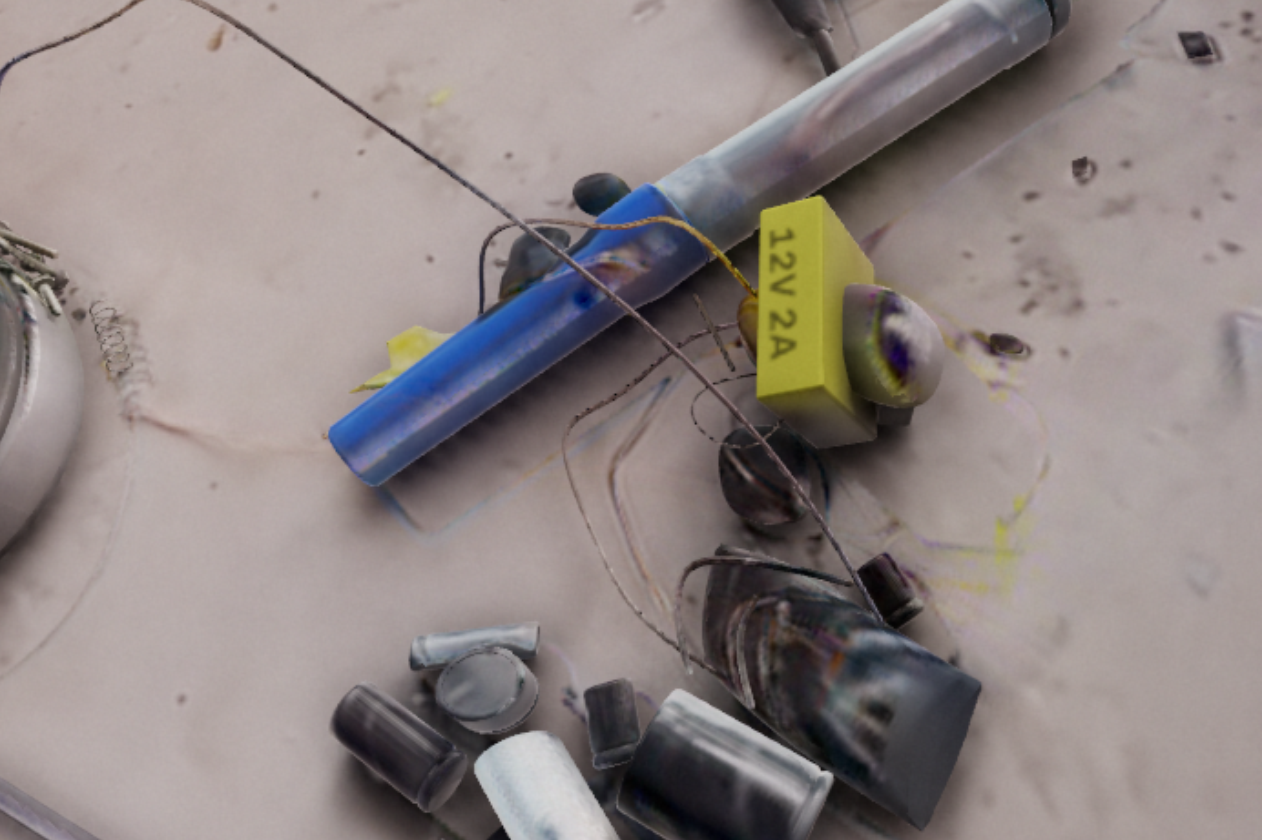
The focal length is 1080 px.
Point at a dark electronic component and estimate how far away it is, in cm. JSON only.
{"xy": [810, 684], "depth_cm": 16.2}
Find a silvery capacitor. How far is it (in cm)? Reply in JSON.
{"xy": [557, 829], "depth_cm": 15.5}
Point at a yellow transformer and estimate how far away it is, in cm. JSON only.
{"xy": [861, 345], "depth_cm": 17.4}
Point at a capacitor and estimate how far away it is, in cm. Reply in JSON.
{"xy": [734, 813], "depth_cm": 15.0}
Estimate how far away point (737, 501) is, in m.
0.184
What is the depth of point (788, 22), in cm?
22.6
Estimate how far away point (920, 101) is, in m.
0.204
